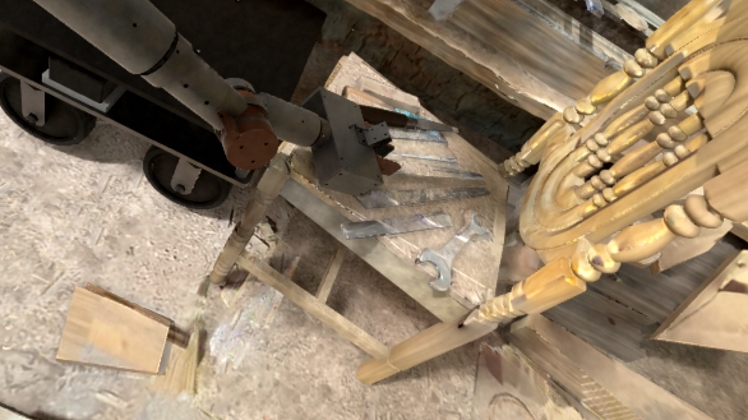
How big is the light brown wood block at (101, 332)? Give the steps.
True size ≈ 16.9 cm
Endpoints: (65, 323), (163, 350)
Apparent size = √((163 - 65)² + (350 - 323)²) = 102 px
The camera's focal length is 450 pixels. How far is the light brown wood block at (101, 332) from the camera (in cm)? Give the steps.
Depth = focal length × true size / apparent size = 450 × 16.9 / 102 = 74.6 cm
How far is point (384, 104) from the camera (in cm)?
81.8
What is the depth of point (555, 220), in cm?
66.0
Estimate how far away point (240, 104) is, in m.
0.461
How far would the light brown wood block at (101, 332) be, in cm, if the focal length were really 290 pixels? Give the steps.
Depth = focal length × true size / apparent size = 290 × 16.9 / 102 = 48.0 cm
